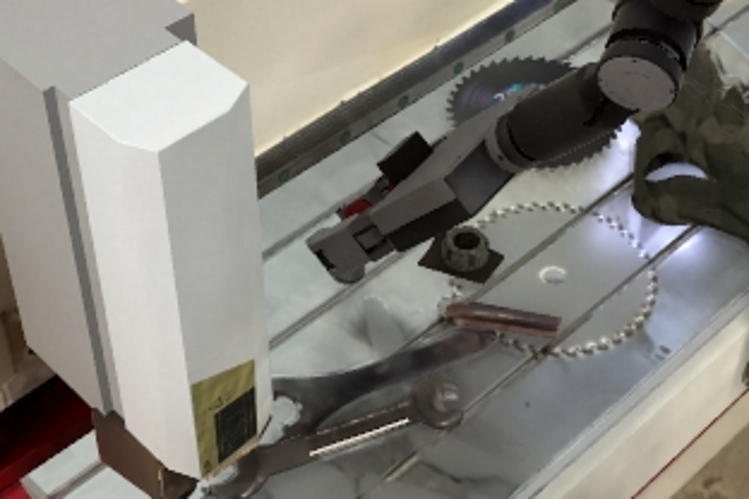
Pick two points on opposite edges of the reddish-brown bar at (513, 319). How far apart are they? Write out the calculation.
Physical size: about 10.2 cm
Edge pixels: (447, 309), (559, 327)
Size in the image = sqrt((559 - 447)^2 + (327 - 309)^2) = 113 px
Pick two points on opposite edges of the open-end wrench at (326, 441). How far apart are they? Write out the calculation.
Physical size: about 19.0 cm
Edge pixels: (230, 475), (441, 402)
Size in the image = sqrt((441 - 230)^2 + (475 - 402)^2) = 223 px
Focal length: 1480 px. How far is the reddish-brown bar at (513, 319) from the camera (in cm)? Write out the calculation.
Depth = focal length * physical size / size in the image = 1480 * 10.2 / 113 = 133.6 cm
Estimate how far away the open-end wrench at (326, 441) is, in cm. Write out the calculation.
Depth = focal length * physical size / size in the image = 1480 * 19.0 / 223 = 126.1 cm
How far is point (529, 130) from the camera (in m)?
1.10
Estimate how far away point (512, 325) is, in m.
1.34
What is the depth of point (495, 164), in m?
1.14
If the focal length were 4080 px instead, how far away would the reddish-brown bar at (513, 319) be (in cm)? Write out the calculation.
Depth = focal length * physical size / size in the image = 4080 * 10.2 / 113 = 368.3 cm
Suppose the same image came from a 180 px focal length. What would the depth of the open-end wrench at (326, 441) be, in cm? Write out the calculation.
Depth = focal length * physical size / size in the image = 180 * 19.0 / 223 = 15.3 cm
